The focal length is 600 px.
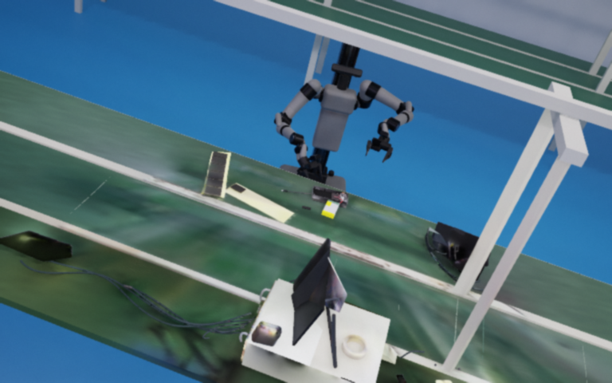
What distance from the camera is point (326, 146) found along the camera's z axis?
368.1cm

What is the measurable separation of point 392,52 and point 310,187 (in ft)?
3.767

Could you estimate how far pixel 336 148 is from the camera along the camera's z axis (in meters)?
3.685

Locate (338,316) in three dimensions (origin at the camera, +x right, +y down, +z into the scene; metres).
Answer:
(0.110, 0.425, 2.028)

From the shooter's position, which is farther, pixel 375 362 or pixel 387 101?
pixel 387 101

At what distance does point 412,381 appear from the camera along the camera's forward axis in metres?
2.025

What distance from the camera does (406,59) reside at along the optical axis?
1.790m

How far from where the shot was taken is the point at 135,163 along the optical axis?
8.788 ft

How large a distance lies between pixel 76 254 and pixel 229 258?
0.558 meters

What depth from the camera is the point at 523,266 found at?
271.0 centimetres

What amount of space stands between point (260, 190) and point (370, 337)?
989 mm

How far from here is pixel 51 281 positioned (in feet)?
6.643

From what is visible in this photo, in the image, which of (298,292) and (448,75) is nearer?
(448,75)

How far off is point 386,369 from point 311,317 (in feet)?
1.322

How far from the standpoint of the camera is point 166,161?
2747 mm

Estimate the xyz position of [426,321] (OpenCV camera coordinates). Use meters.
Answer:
(0.466, 0.499, 2.295)

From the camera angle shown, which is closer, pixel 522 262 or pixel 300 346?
pixel 300 346
